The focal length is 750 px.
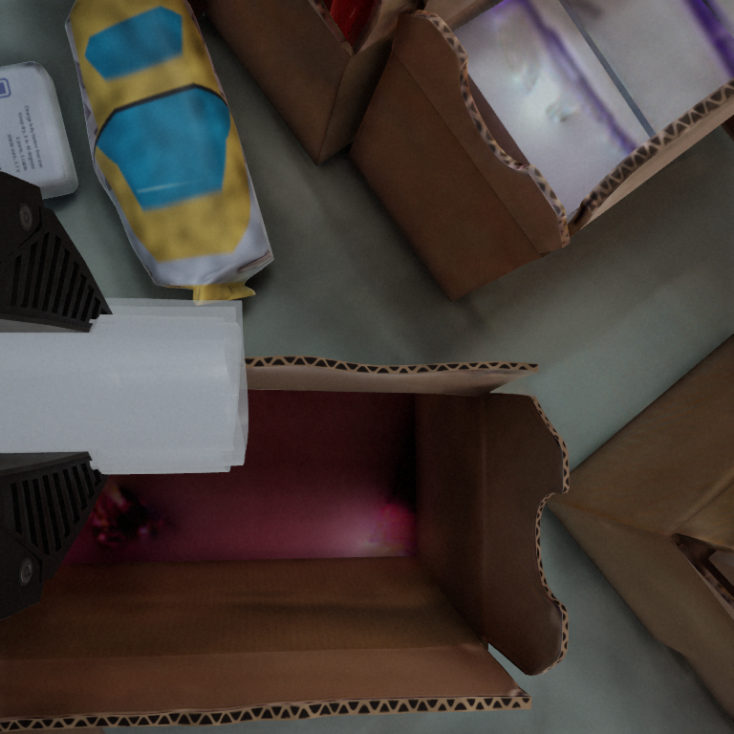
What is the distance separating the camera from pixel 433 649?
30.8 cm

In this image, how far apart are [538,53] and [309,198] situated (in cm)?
16.1

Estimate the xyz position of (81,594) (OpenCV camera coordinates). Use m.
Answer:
(-0.139, 0.111, 0.365)

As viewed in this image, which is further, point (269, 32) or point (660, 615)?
point (660, 615)

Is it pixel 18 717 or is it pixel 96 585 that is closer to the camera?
pixel 18 717

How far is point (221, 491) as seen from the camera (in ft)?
1.410

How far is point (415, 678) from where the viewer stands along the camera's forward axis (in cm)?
27.2

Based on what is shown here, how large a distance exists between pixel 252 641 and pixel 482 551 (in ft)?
0.333

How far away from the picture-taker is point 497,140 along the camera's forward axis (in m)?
0.341

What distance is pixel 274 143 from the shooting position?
0.442 meters

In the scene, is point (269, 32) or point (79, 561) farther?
point (79, 561)

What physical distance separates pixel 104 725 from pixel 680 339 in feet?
1.276

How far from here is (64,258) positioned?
0.568 ft

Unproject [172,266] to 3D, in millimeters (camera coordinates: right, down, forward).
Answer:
(-97, -50, 374)

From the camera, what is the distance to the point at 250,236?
1.262 feet

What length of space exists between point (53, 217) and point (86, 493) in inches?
2.57

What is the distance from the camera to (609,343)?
0.468 meters

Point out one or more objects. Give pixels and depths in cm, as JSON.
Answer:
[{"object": "white roll", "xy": [168, 383], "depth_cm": 18.1}, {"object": "carton", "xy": [432, 120], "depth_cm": 32.3}]
